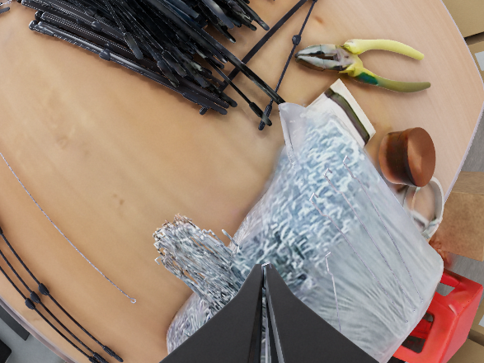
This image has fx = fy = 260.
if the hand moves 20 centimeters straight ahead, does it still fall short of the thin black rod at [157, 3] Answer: no
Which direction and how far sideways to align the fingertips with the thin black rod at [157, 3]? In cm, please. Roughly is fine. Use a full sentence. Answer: The lateral shift required before the jaws line up with the thin black rod at [157, 3] is 7 centimeters left.
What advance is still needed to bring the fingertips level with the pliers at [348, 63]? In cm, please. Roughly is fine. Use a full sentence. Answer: The gripper's remaining advance to be level with the pliers at [348, 63] is 15 centimeters.
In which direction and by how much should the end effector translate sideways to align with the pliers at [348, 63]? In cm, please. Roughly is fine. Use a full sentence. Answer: In the left-right direction, the pliers at [348, 63] is displaced from the claw by 8 centimeters right.
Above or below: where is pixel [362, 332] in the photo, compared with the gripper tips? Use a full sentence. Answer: Pixel [362, 332] appears below the gripper tips in the photo.
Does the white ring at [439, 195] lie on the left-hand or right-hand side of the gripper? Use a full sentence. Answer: From the hand's current position, the white ring at [439, 195] is to the right.
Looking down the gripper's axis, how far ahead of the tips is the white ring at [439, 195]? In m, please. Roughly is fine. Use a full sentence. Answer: The remaining forward travel before the fingers are even with the white ring at [439, 195] is 0.16 meters.
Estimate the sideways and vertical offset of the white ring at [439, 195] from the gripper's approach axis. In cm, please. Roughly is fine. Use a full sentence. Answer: In the gripper's own frame, pointing the fingers straight at the white ring at [439, 195] calls for a shift of 23 centimeters right and 4 centimeters down.
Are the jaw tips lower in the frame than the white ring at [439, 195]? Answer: Yes.
